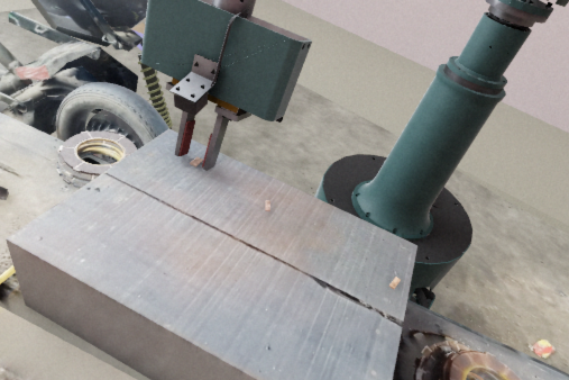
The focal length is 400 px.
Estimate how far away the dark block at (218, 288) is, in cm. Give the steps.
Actual size ≈ 32.4 cm
Opposite edges: (49, 209), (393, 371)
Size in the image = √((393 - 49)² + (371 - 209)²) = 380 px
Depth = focal length × actual size / size in the image = 400 × 32.4 / 380 = 34.1 cm
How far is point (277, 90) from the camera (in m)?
0.356
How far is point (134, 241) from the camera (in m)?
0.351
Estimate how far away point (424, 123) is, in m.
0.945
